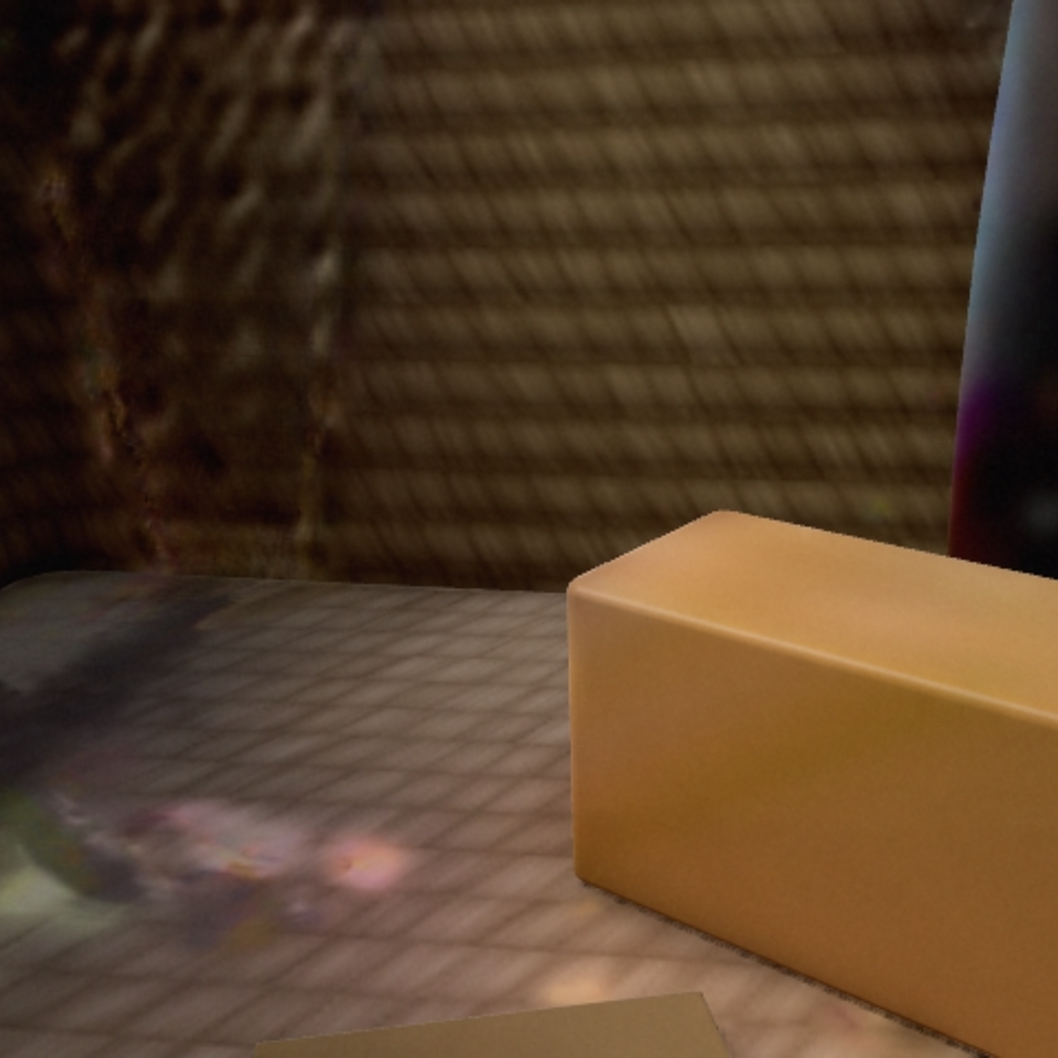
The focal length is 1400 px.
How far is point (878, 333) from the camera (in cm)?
24.7
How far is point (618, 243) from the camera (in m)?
0.253
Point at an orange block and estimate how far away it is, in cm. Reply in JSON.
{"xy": [931, 880], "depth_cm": 14.2}
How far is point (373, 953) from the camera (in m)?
0.164
